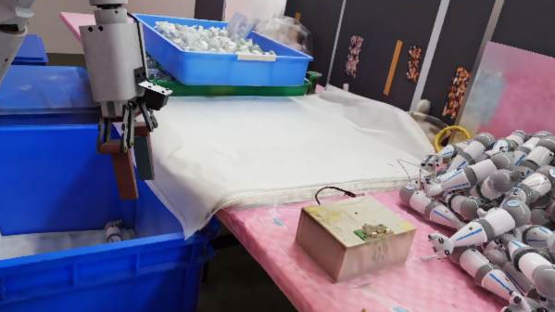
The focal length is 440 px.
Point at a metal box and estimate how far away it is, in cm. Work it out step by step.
Location: (380, 240)
Edges: (302, 248), (416, 227)
Span in pixels = √((416 - 302)² + (248 - 227)²) = 116 px
Real span ≈ 15.0 cm
Depth = focal length × real span / span in pixels = 440 × 15.0 / 116 = 56.9 cm
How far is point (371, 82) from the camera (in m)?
1.24
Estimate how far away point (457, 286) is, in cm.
55.5
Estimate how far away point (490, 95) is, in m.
0.93
